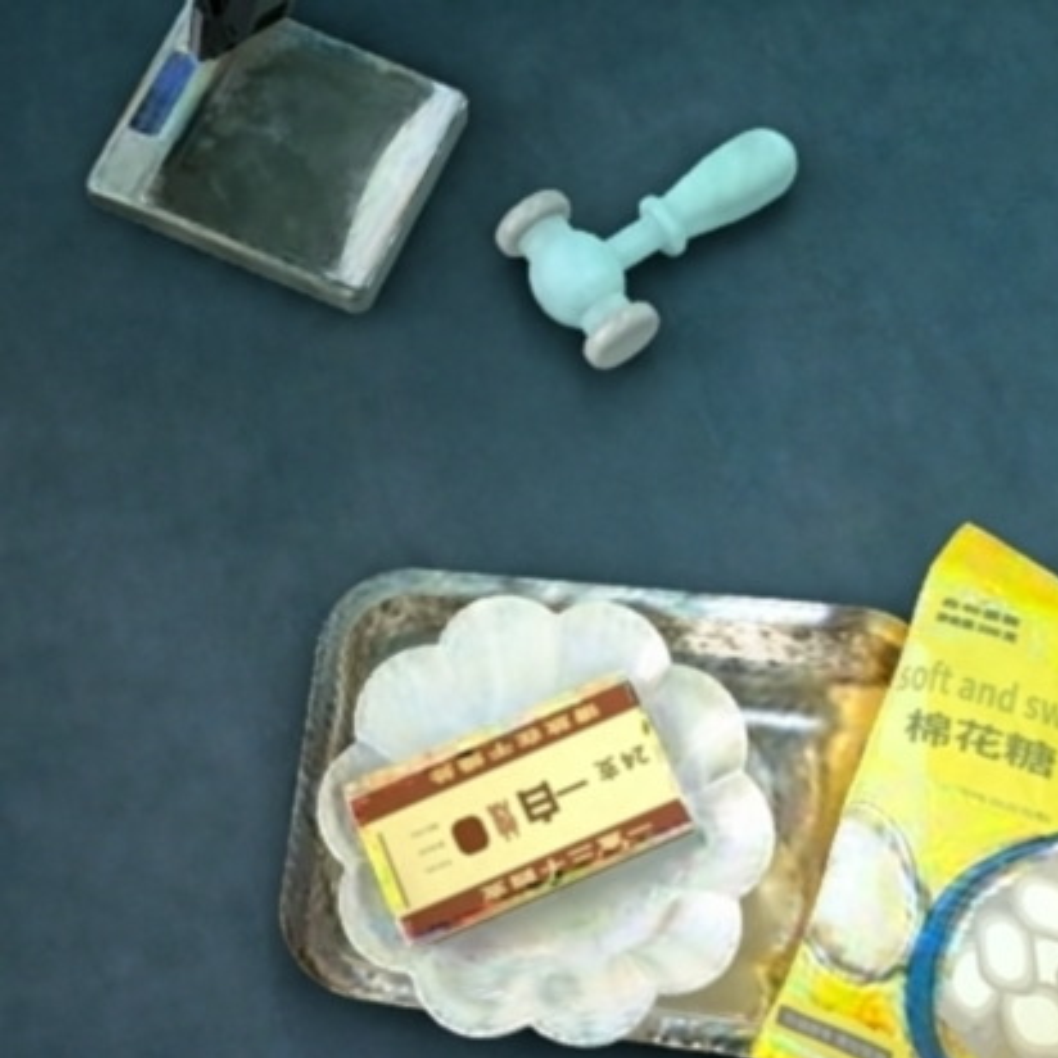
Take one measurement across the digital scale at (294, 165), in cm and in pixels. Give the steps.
Physical size ≈ 12.8 cm
Edges: (138, 89), (421, 208)
Size in pixels = √((421 − 138)² + (208 − 89)²) = 307 px
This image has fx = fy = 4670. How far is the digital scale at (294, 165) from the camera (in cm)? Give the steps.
Depth = focal length × physical size / size in pixels = 4670 × 12.8 / 307 = 194.7 cm
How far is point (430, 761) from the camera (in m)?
1.809
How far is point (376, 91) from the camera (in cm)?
192.2
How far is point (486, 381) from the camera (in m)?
1.898
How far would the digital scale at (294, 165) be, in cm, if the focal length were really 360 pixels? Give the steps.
Depth = focal length × physical size / size in pixels = 360 × 12.8 / 307 = 15.0 cm
